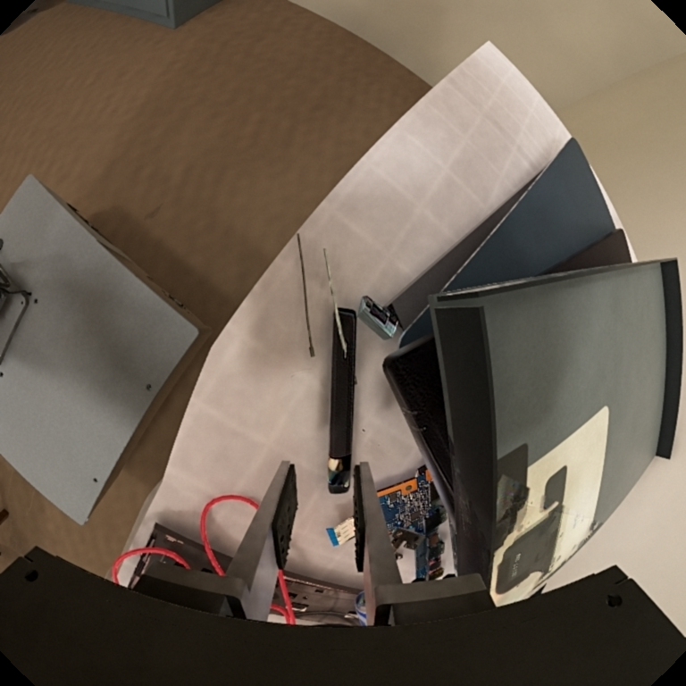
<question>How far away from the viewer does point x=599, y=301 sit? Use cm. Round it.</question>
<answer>About 15 cm</answer>
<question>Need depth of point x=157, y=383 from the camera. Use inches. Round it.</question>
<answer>About 20 in</answer>
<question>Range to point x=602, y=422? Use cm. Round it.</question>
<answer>About 16 cm</answer>
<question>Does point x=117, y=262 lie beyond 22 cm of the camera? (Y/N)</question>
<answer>Y</answer>
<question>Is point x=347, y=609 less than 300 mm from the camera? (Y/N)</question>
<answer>Y</answer>
